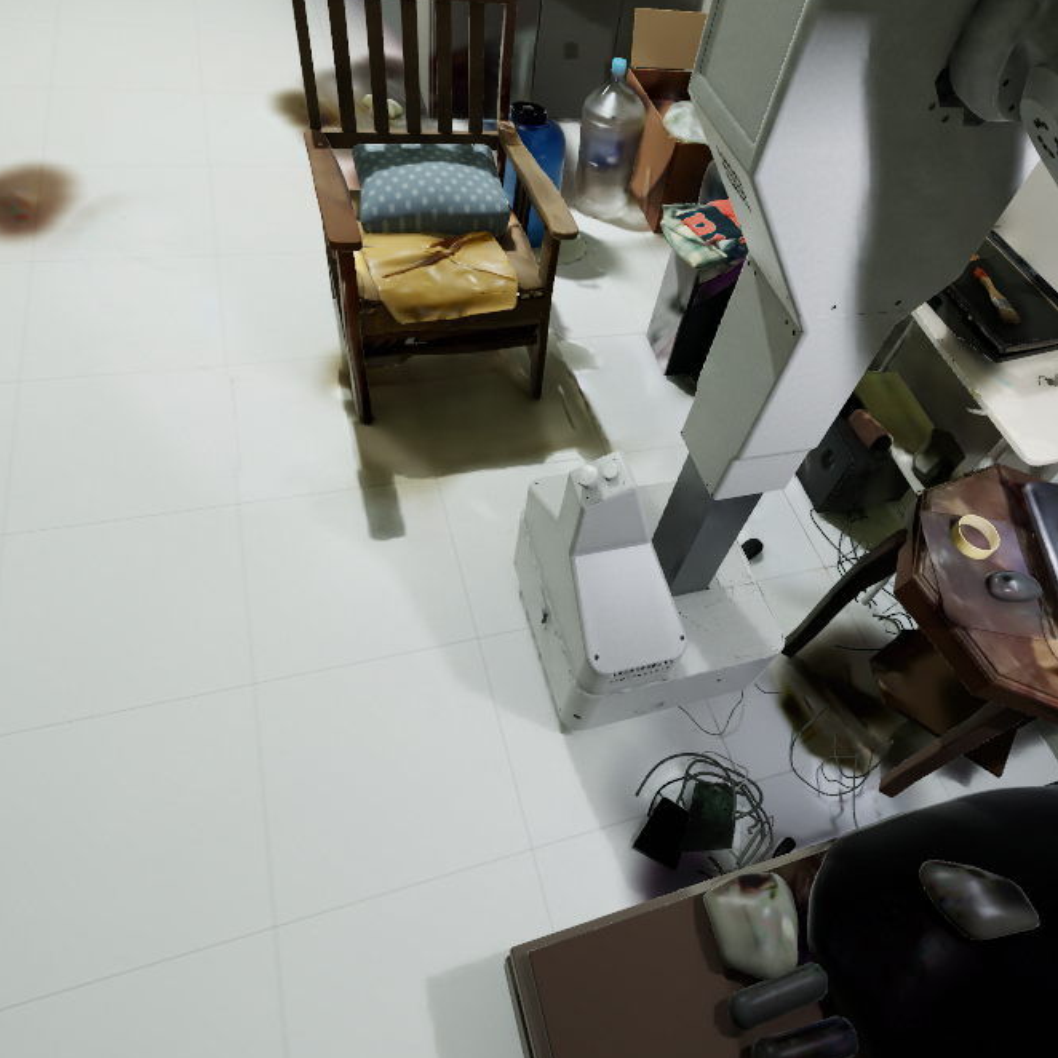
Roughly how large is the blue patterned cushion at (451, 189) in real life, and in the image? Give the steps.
True size ≈ 36.4 cm
Endpoints: (359, 186), (503, 191)
Apparent size = √((503 - 359)² + (191 - 186)²) = 144 px
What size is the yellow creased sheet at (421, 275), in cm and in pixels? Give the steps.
True size ≈ 37.0 cm
Endpoints: (367, 271), (517, 284)
Apparent size = √((517 - 367)² + (284 - 271)²) = 151 px
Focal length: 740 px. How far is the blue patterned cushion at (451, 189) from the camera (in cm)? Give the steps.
Depth = focal length × true size / apparent size = 740 × 36.4 / 144 = 187.1 cm
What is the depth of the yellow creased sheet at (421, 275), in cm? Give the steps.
Depth = focal length × true size / apparent size = 740 × 37.0 / 151 = 181.3 cm
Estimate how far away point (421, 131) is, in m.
2.002
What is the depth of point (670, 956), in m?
1.262
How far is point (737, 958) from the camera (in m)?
1.230
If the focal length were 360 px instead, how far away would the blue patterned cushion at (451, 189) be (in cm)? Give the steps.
Depth = focal length × true size / apparent size = 360 × 36.4 / 144 = 91.0 cm
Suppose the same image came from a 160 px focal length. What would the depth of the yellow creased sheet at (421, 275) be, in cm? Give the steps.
Depth = focal length × true size / apparent size = 160 × 37.0 / 151 = 39.2 cm
